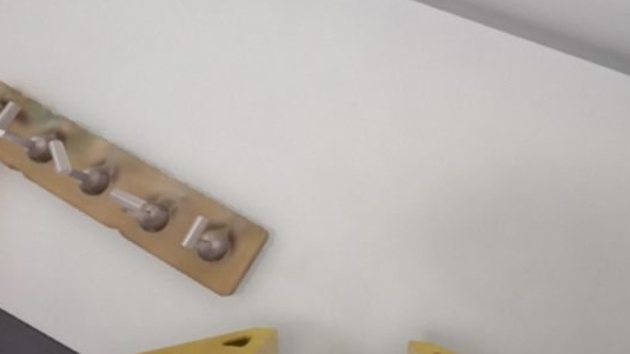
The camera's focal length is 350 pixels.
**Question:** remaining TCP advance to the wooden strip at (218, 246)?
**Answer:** Approx. 17 mm

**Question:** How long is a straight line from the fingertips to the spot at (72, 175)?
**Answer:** Approx. 92 mm

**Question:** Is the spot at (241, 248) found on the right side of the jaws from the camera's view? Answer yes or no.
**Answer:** No

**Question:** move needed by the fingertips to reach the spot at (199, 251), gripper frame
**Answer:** Left 43 mm / up 19 mm / forward 16 mm

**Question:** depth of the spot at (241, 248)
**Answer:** Approx. 108 mm

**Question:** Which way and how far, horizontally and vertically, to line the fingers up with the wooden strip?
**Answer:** Left 37 mm / up 20 mm

